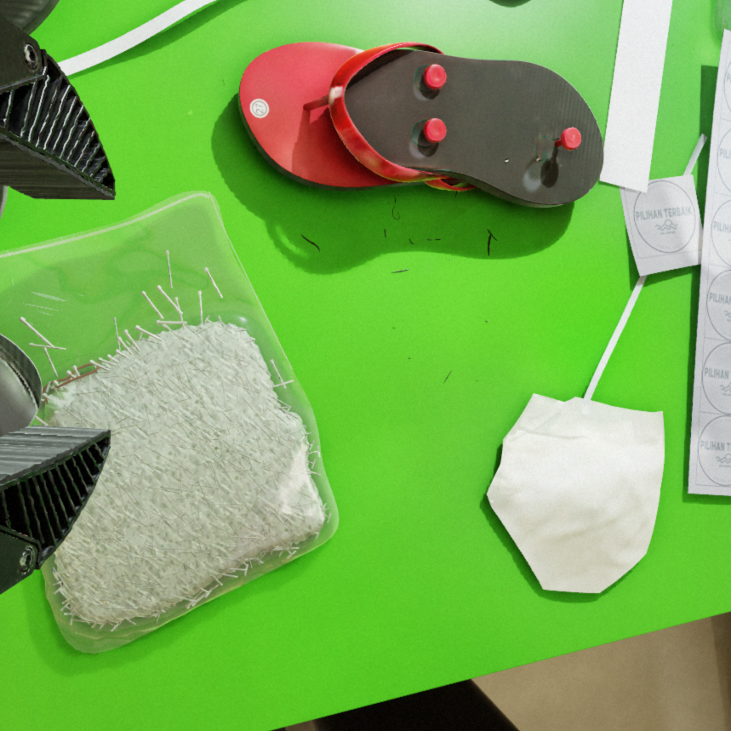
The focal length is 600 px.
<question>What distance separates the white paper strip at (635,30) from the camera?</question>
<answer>392 millimetres</answer>
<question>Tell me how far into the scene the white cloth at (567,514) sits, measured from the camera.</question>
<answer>361 millimetres</answer>
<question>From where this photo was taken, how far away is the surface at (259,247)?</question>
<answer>318 millimetres</answer>
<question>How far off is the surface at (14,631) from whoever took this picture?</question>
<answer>282 millimetres</answer>
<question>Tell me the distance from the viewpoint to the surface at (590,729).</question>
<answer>1422 millimetres</answer>
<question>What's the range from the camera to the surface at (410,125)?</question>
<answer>311 millimetres</answer>
